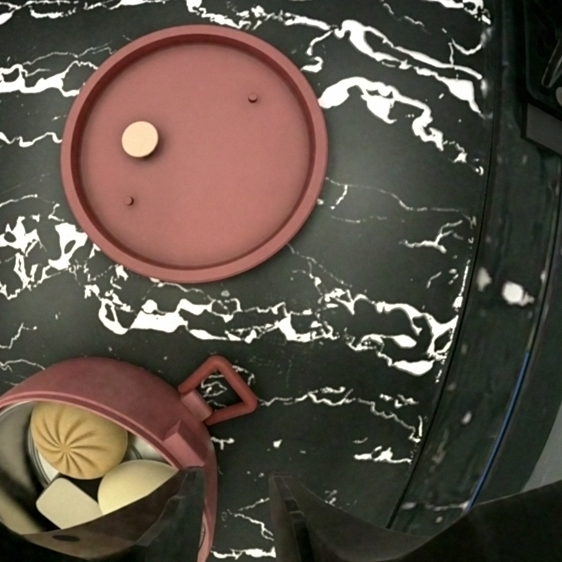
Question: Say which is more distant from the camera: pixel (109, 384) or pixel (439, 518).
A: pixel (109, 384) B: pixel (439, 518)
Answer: B

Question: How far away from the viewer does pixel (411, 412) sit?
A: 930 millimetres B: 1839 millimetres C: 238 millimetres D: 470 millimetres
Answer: C

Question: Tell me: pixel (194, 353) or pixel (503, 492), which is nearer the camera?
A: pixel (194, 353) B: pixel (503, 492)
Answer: A

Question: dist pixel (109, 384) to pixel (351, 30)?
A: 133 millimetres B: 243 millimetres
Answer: B

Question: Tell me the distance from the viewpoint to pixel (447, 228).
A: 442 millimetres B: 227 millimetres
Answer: B

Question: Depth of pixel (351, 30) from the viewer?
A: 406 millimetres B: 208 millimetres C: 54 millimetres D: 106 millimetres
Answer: B

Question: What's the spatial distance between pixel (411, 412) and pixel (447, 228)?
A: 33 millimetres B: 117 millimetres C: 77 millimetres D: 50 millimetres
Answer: B

